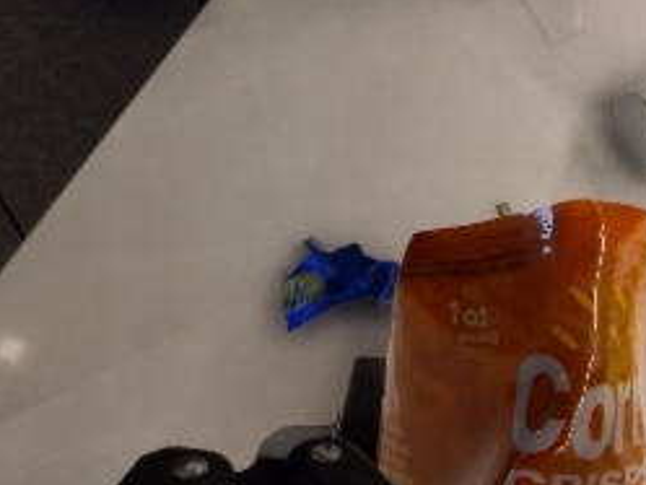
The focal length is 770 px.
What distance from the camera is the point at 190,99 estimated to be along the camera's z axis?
1.094ft

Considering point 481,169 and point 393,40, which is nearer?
point 481,169

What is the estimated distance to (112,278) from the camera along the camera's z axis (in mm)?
291

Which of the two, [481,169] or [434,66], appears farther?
[434,66]

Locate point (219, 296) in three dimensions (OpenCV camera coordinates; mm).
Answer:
(-36, 20, 289)

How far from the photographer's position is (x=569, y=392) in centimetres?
15.9

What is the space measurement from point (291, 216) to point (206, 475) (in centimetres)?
20.3

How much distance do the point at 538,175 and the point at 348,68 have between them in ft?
0.316

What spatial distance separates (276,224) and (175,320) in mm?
53

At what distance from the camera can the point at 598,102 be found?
0.344m

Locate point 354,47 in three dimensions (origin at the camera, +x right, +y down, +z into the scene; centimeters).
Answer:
(1.6, -8.8, 35.3)

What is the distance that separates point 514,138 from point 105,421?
198mm

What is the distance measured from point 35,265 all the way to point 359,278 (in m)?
0.114

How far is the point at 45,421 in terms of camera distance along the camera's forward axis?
0.265m

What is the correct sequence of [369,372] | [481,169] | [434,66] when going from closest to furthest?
[369,372]
[481,169]
[434,66]

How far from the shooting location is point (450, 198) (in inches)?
12.35

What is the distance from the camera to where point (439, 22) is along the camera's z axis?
0.364 m

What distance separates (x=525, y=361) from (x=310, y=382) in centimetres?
11.8

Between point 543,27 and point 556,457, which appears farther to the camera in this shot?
point 543,27

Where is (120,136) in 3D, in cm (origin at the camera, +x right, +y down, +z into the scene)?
(-7.7, -4.2, 32.3)

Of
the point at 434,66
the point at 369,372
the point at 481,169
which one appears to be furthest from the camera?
the point at 434,66

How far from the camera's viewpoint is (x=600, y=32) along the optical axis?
366mm

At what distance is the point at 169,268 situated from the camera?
0.964ft
